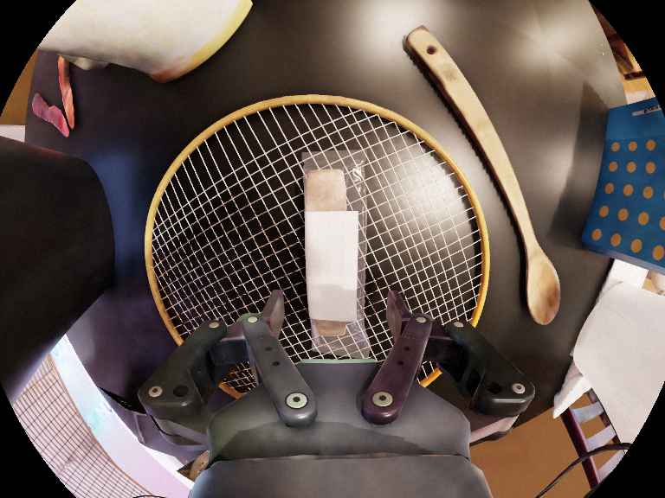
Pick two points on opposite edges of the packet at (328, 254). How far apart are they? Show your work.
Physical span: about 3.8 cm
Edges: (305, 255), (366, 254)
Span in the image = sqrt((366 - 305)^2 + (255 - 254)^2) = 61 px
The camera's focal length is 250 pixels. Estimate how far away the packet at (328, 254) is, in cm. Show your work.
Depth = focal length * physical span / span in the image = 250 * 3.8 / 61 = 15.6 cm
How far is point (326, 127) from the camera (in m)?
0.16
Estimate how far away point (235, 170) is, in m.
0.16
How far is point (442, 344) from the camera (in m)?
0.10
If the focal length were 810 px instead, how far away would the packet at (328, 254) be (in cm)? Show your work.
Depth = focal length * physical span / span in the image = 810 * 3.8 / 61 = 50.5 cm
